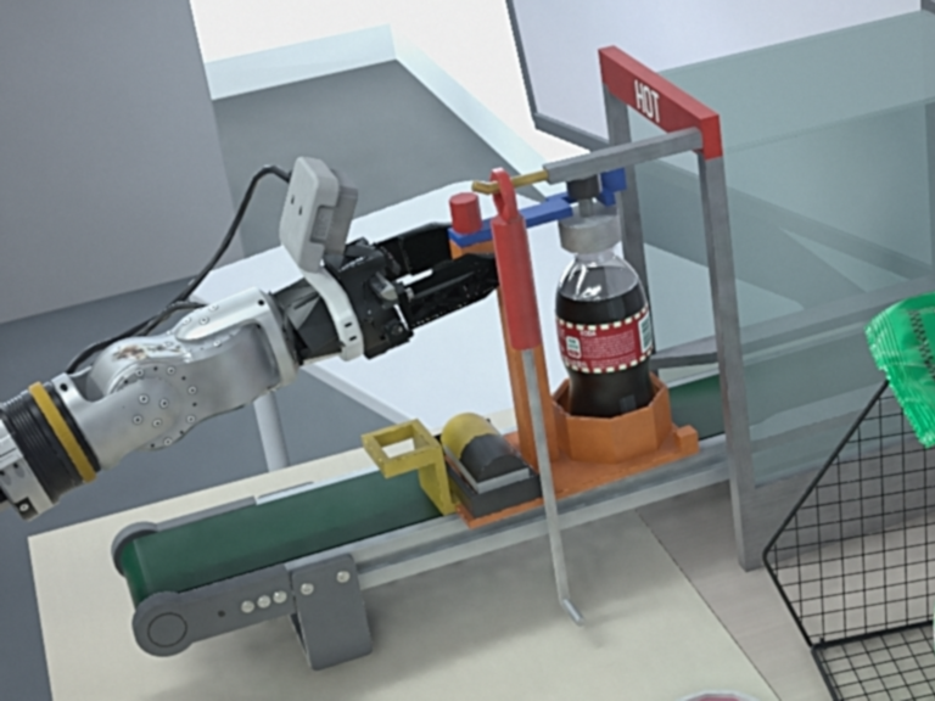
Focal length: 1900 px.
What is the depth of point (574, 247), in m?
1.17
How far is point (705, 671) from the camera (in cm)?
114.4
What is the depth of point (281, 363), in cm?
110.2
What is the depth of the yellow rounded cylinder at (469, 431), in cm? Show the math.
True size ≈ 3.3 cm
Endpoints: (445, 452), (484, 418)
Size in pixels = √((484 - 445)² + (452 - 418)²) = 52 px
Distance from the camera = focal length · true size / size in pixels = 1900 · 3.3 / 52 = 120.6 cm
